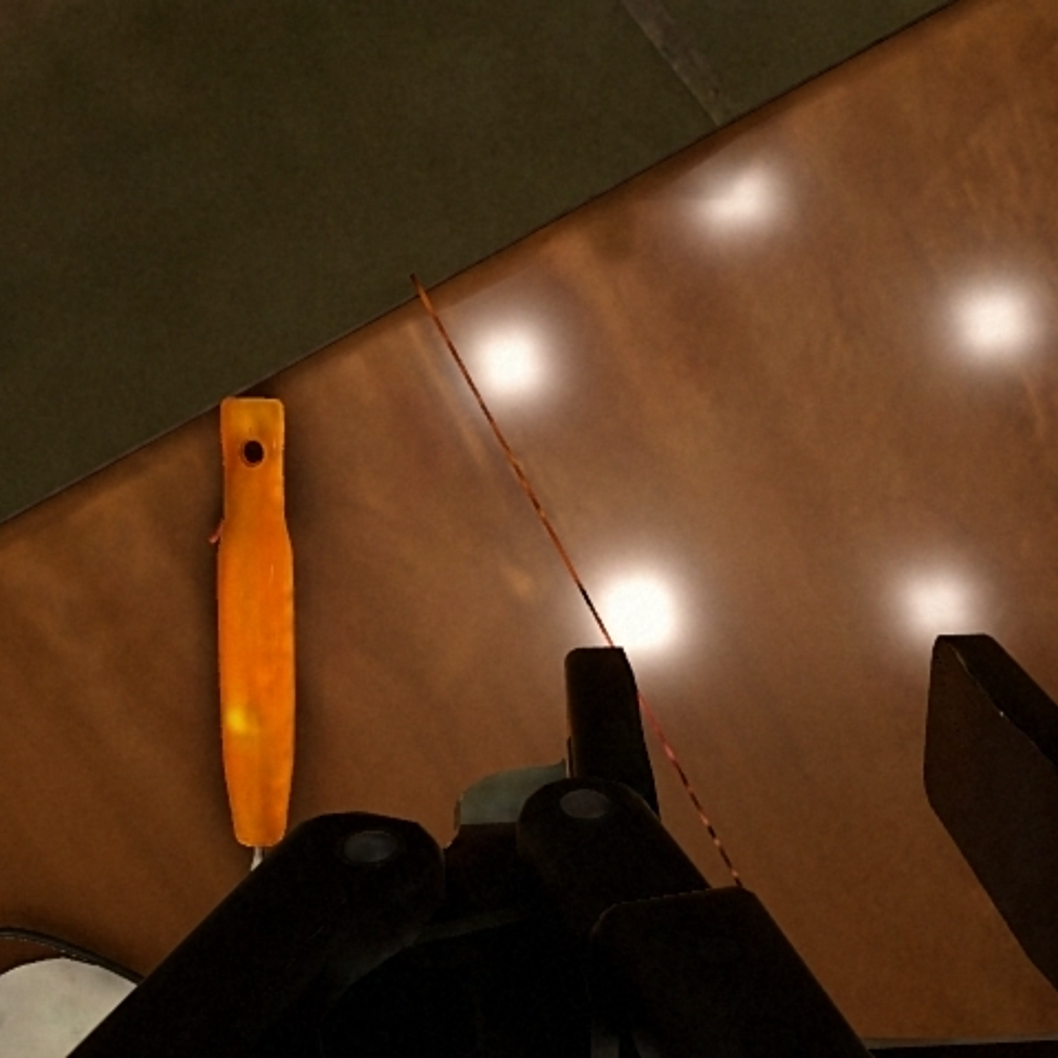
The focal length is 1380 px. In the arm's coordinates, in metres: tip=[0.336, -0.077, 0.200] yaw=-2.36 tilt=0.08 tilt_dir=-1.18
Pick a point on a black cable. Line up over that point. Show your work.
Black cable: pixel (14, 931)
Where the gripper would land: (618, 474)
Offset right in the image ≈ -0.147 m
Offset up in the image ≈ -0.105 m
Image right, in the arm's axes = (cos(yaw), sin(yaw)) = (cos(-2.36), sin(-2.36)) = (-0.710, -0.704)
Image up, in the arm's axes = (-sin(yaw), cos(yaw)) = (0.704, -0.710)
Move = offset right × image right + offset up × image up = -0.147 × (-0.710, -0.704) + (-0.105) × (0.704, -0.710) = (0.030, 0.178) m
Target = tip + move = (0.336, -0.077) + (0.030, 0.178) = (0.366, 0.101) m
Length of the move = √(0.030² + 0.178²) = 0.181 m
Lined up before moving (within 0.02 m)? 0.181 ≥ 0.02, so no
